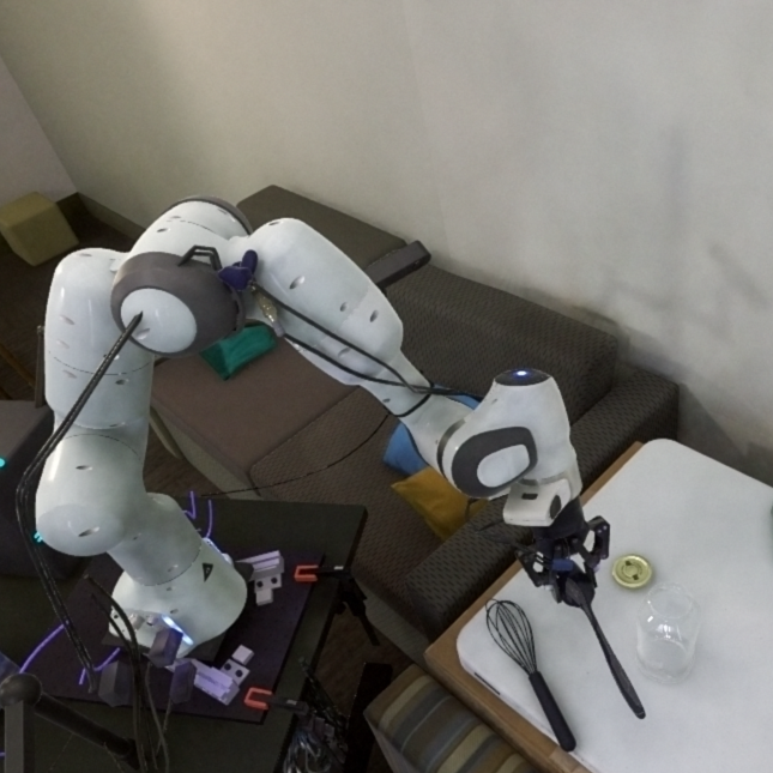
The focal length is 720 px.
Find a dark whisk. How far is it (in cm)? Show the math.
Position in the image: (541, 686)
Edge pixels: (495, 599), (571, 751)
Apparent size = sqrt((571 - 495)^2 + (751 - 599)^2) = 170 px
Actual size: about 26.1 cm
Distance from the camera = focal length * actual size / apparent size = 720 * 26.1 / 170 = 110.5 cm
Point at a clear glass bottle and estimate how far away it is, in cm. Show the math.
Position in the image: (668, 632)
Edge pixels: (636, 626), (696, 637)
Apparent size = sqrt((696 - 636)^2 + (637 - 626)^2) = 61 px
Actual size: about 8.0 cm
Distance from the camera = focal length * actual size / apparent size = 720 * 8.0 / 61 = 94.4 cm
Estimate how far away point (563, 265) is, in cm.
163.4
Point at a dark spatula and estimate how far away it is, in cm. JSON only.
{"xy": [581, 591], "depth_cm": 102.9}
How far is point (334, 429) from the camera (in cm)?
191.1
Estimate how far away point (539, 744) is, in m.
1.07
